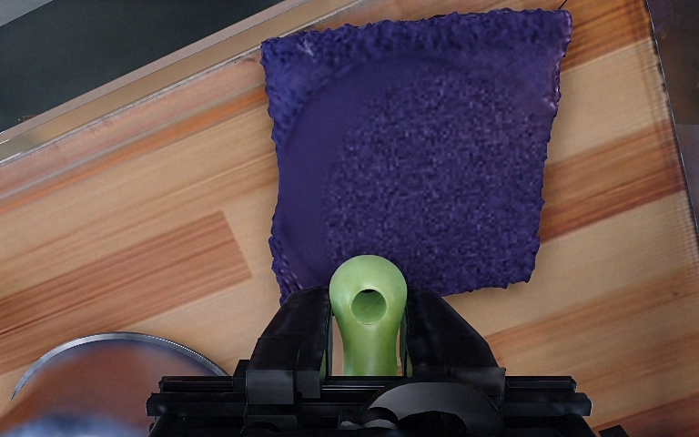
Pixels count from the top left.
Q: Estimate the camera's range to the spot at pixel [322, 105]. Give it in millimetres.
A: 143 millimetres
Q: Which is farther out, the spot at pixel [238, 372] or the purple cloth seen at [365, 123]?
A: the purple cloth seen at [365, 123]
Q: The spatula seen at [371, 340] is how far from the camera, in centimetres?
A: 12.4 centimetres
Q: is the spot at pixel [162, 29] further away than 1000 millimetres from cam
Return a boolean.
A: false
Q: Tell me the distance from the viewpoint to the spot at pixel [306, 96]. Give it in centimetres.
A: 14.2 centimetres
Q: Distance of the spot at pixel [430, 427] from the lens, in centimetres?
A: 8.4 centimetres
